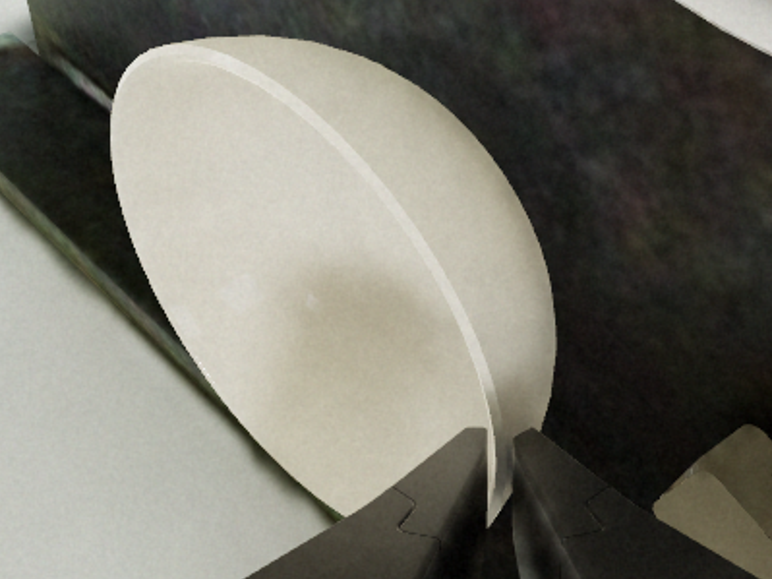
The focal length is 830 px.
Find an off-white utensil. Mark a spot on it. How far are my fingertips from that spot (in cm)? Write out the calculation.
Where the fingertips would meet: pixel (504, 444), depth ~ 15.2 cm
Off-white utensil: pixel (358, 252), depth ~ 21.6 cm
Forward = object depth - fingertip depth = 21.6 - 15.2 = 6.4 cm
Right of the fingertips ~ -3.7 cm
Down from the fingertips ~ -3.4 cm
Distance = sqrt(forward**2 + right**2 + down**2) = sqrt(6.4**2 + (-3.7)**2 + (-3.4)**2) = 8.1 cm
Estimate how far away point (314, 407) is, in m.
0.218
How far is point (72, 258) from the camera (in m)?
0.337
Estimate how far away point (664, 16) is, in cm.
17.1
